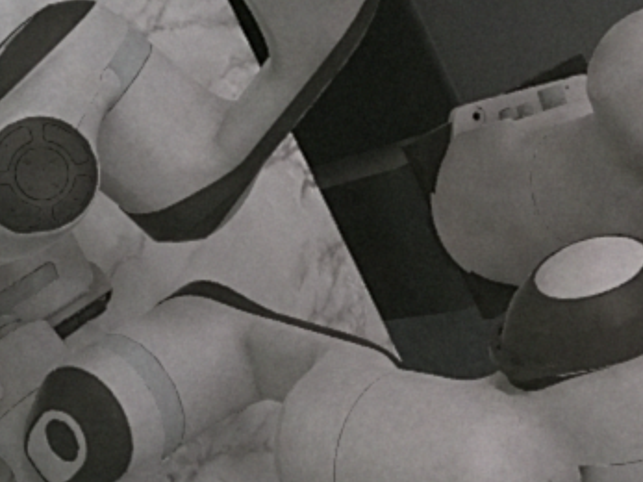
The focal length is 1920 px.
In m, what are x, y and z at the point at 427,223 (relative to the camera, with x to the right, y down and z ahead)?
(0.093, -0.015, 1.678)

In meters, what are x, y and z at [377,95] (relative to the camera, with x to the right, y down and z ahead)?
(0.056, -0.146, 1.922)

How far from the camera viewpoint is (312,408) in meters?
1.17

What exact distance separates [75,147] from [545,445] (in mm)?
333

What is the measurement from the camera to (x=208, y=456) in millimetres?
1568

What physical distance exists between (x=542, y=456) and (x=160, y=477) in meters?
0.35

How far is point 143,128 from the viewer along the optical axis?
1.22 m

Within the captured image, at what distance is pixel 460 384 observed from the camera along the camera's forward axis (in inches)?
44.77

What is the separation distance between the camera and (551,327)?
107.4 centimetres

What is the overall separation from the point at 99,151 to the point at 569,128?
1.475ft

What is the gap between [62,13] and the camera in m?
1.22

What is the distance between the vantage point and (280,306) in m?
1.61

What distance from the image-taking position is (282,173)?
5.318ft

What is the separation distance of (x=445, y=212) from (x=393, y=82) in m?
0.27

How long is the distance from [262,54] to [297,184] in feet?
1.61

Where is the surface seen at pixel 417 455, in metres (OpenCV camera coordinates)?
(0.055, 0.123, 1.102)

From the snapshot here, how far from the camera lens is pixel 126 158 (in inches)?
48.35
